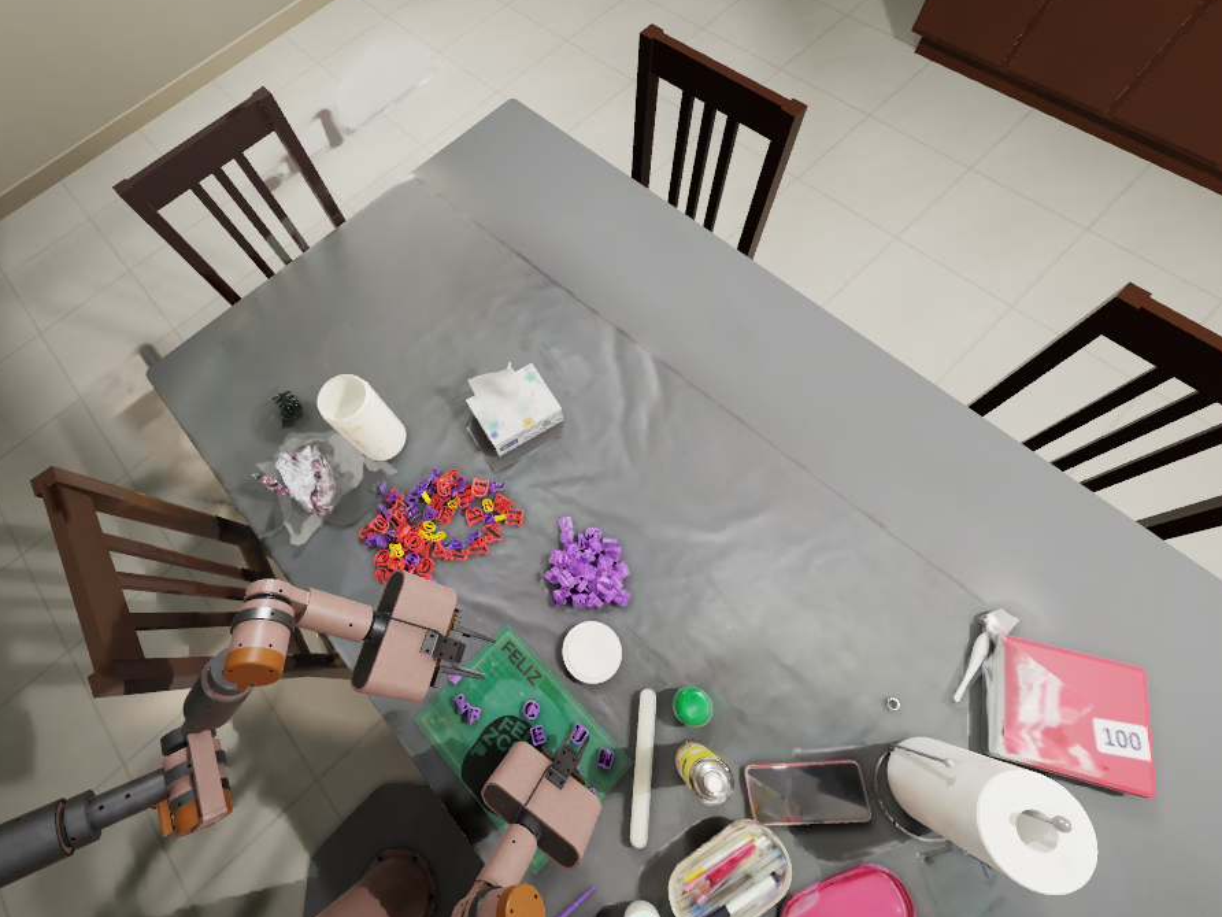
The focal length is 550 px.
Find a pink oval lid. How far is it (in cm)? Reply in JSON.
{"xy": [882, 914], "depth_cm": 78.4}
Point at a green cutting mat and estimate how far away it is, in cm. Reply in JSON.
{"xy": [550, 697], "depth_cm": 93.6}
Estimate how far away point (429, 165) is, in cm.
141.9
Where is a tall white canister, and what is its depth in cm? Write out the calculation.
Pixel: (351, 410)
Edge pixels: (326, 382), (397, 453)
Size in the image = sqrt((397 - 326)^2 + (453 - 382)^2) = 100 px
Real size: about 20.1 cm
Depth = focal length * real size / size in the image = 550 * 20.1 / 100 = 110.5 cm
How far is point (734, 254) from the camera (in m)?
1.213
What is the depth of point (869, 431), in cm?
103.8
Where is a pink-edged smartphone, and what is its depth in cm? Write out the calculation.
Pixel: (822, 779)
Edge pixels: (748, 795), (865, 790)
Size in the image = sqrt((865 - 748)^2 + (795 - 790)^2) = 117 px
Real size: about 17.2 cm
Depth = focal length * real size / size in the image = 550 * 17.2 / 117 = 80.9 cm
